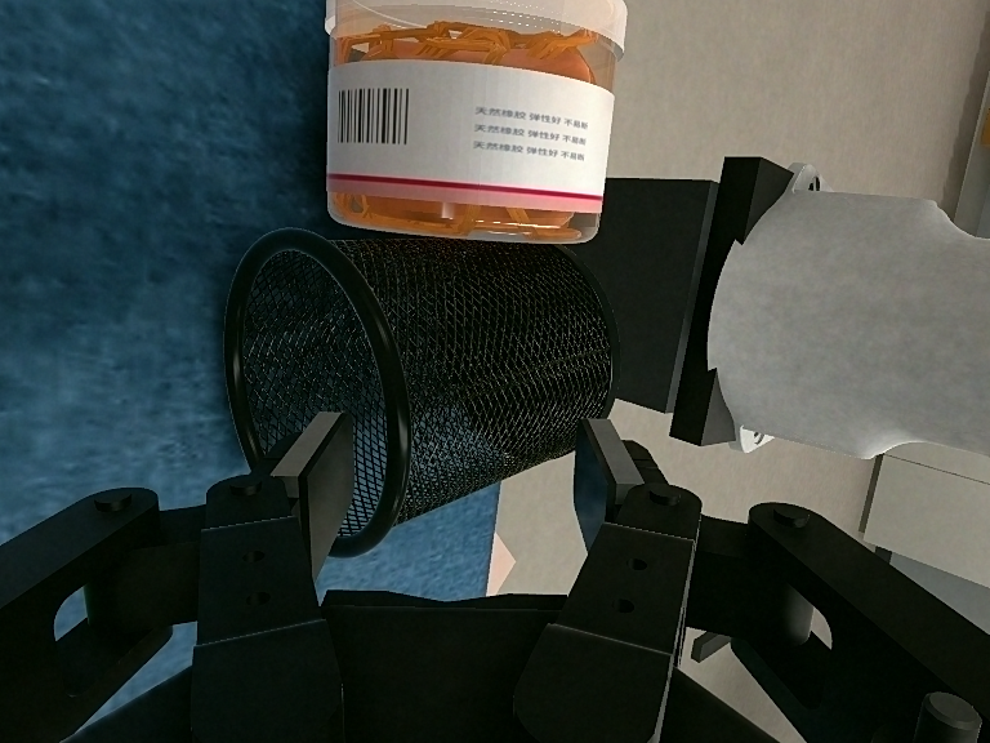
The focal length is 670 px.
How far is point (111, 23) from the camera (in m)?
0.172
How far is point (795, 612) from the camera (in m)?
0.102
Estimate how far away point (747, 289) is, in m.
0.376
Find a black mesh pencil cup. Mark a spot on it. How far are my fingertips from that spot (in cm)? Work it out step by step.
Where the fingertips would meet: pixel (464, 461), depth ≈ 15.2 cm
Black mesh pencil cup: pixel (526, 361), depth ≈ 24.2 cm
Forward = object depth - fingertip depth = 24.2 - 15.2 = 9.0 cm
Right of the fingertips ≈ 1.8 cm
Down from the fingertips ≈ -2.4 cm
Straight-line distance = √(forward² + right² + down²) = √(9.0² + 1.8² + (-2.4)²) = 9.5 cm
